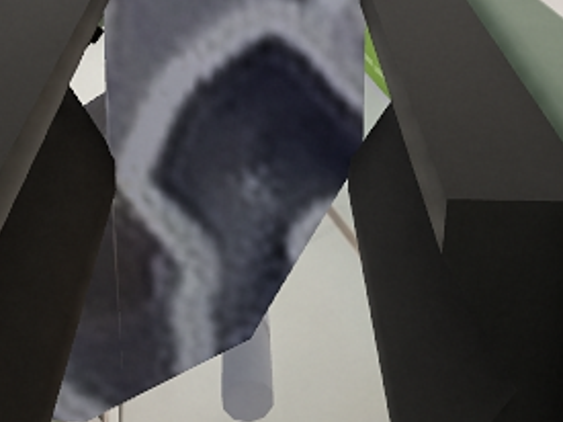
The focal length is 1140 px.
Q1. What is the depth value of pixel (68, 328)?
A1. 7.9 cm

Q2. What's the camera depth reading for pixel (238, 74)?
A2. 10.2 cm

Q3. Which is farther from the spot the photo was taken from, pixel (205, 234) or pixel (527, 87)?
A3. pixel (205, 234)

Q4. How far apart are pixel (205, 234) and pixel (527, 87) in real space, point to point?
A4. 4.6 cm

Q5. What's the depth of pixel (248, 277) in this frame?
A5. 11.1 cm

